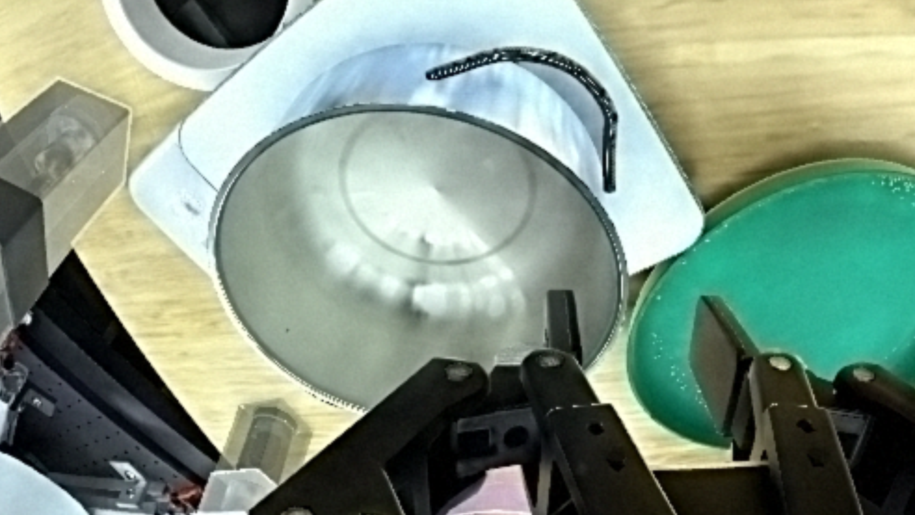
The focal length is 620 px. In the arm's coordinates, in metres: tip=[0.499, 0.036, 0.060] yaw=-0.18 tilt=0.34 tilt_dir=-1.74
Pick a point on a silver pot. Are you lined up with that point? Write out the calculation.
Silver pot: at (326, 244)
Where the gripper would land: (611, 199)
Error right in the image ≈ -0.105 m
Error up in the image ≈ -0.022 m
Image right, in the arm's axes = (cos(yaw), sin(yaw)) = (cos(-0.18), sin(-0.18)) = (0.984, -0.179)
Image up, in the arm's axes = (-sin(yaw), cos(yaw)) = (0.179, 0.984)
Move = error right · image right + error up · image up = -0.105 · (0.984, -0.179) + (-0.022) · (0.179, 0.984) = (-0.107, -0.003) m
Target = tip + move = (0.499, 0.036) + (-0.107, -0.003) = (0.392, 0.033) m
Distance to move = √((-0.107)² + (-0.003)²) = 0.107 m
Lined up (within 0.02 m)? 0.107 ≥ 0.02, so no
